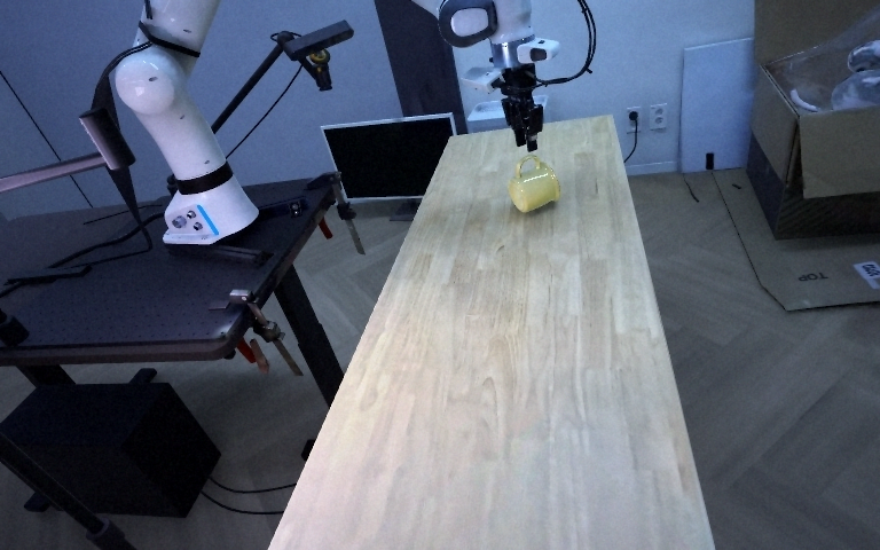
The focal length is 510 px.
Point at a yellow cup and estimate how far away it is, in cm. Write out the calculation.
Location: (540, 188)
Endpoints: (522, 158), (541, 206)
Apparent size = sqrt((541 - 522)^2 + (206 - 158)^2) = 52 px
Real size ≈ 11.4 cm
Distance = focal length * real size / apparent size = 510 * 11.4 / 52 = 111.8 cm
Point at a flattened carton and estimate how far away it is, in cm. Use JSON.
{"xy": [820, 279], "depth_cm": 174.2}
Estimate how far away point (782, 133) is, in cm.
182.2
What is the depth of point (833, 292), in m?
1.680
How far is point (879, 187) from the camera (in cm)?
165.8
